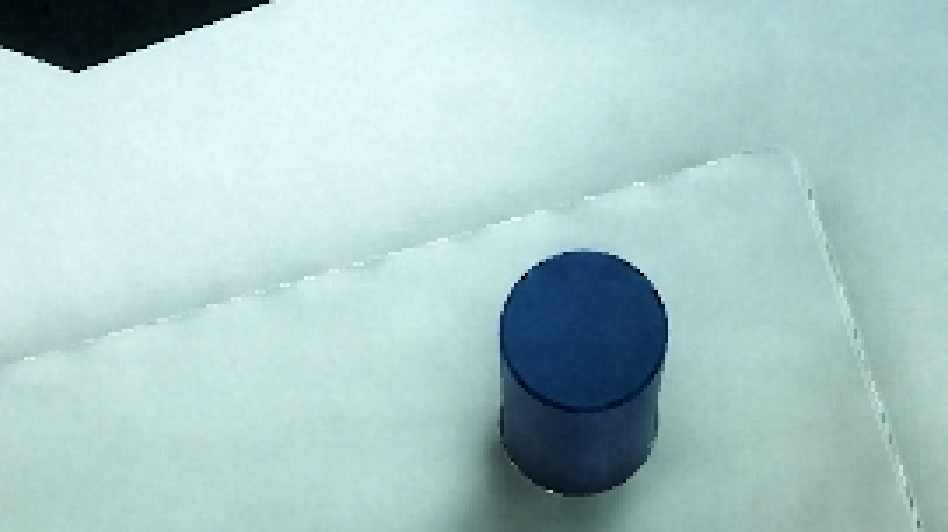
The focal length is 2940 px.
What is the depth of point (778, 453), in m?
0.31
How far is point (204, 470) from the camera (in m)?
0.32
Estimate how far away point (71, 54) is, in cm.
17.4
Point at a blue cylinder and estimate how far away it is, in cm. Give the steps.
Position in the image: (589, 313)
Edges: (500, 372), (660, 372)
Apparent size = 660 - 500 = 160 px
Real size ≈ 1.5 cm
Distance from the camera = focal length · real size / apparent size = 2940 · 1.5 / 160 = 27.6 cm
